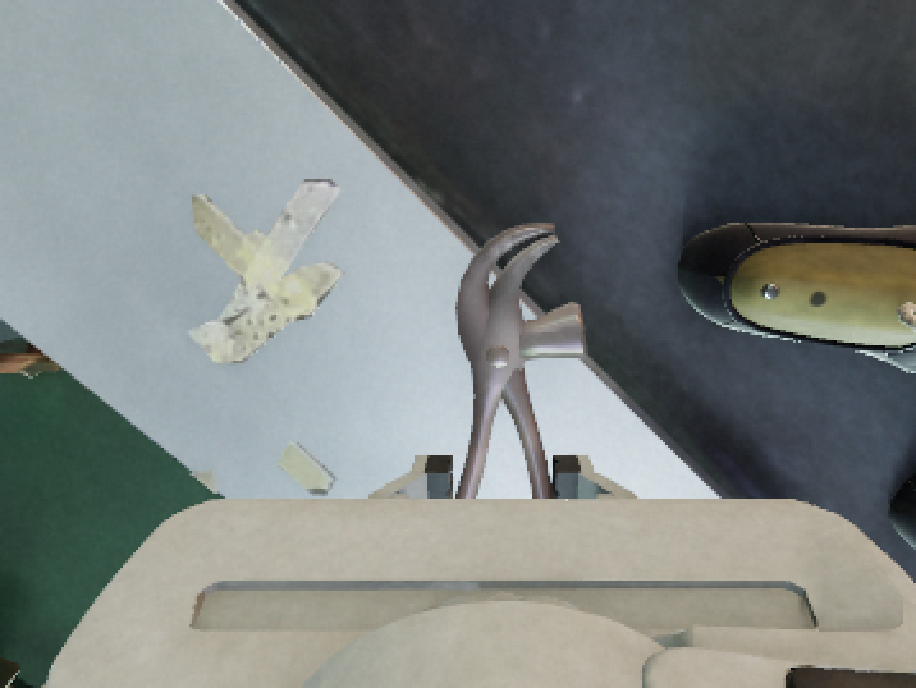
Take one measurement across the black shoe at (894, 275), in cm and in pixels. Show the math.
Real span ≈ 7.4 cm
Edge pixels: (892, 362), (896, 227)
Span in pixels = √((896 − 892)² + (362 − 227)²) = 135 px
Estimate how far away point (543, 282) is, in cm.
33.6
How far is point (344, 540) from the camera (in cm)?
14.5
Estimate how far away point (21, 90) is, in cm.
27.4
